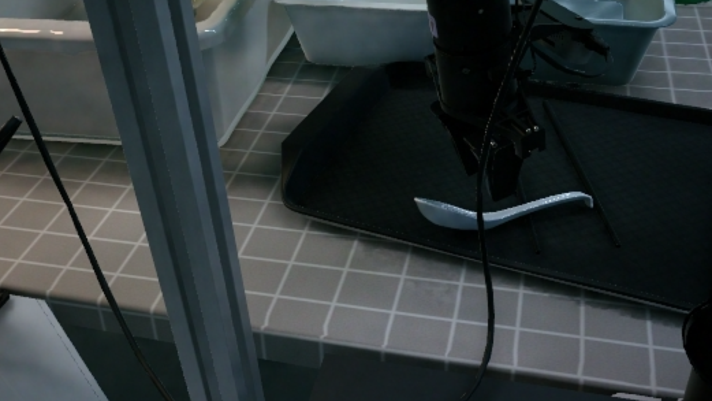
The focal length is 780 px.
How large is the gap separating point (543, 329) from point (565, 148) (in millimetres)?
240

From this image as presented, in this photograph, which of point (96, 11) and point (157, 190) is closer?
point (96, 11)

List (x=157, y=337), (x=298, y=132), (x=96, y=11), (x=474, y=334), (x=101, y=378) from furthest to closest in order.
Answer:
(x=101, y=378), (x=298, y=132), (x=157, y=337), (x=474, y=334), (x=96, y=11)

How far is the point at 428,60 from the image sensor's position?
640 millimetres

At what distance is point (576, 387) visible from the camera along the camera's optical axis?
0.553 metres

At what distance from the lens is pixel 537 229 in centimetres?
67.7

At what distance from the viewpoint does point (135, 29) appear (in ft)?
0.968

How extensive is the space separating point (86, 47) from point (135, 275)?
0.704 feet

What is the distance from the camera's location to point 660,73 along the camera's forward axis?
0.897 metres

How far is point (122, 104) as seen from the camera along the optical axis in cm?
31.8

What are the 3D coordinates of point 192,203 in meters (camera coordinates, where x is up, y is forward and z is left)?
(-0.001, 0.342, 0.072)

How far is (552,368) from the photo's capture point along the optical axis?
55.9 centimetres

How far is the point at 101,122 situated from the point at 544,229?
0.458 metres

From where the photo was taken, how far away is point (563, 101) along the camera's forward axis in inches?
33.33

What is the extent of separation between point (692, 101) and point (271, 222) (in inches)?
18.77

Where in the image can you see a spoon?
(435, 208)

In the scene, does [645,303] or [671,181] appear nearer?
[645,303]

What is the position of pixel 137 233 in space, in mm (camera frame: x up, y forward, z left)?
(-30, 705, 198)
